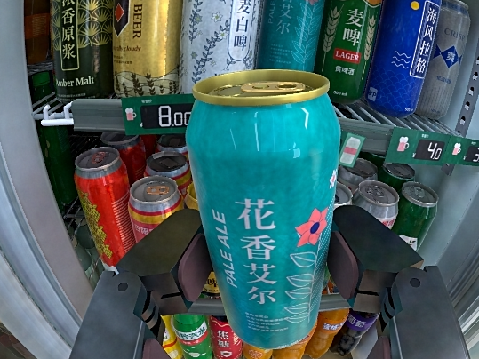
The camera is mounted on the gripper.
Question: How wide is the teal can at 261,205 from the gripper's point of view? Tell me briefly.
Answer: 5.7 cm wide.

Question: From where the camera stands, is the teal can at 261,205 or the tall blue can at 387,89 closer? Tell me briefly.
Answer: The teal can, I think.

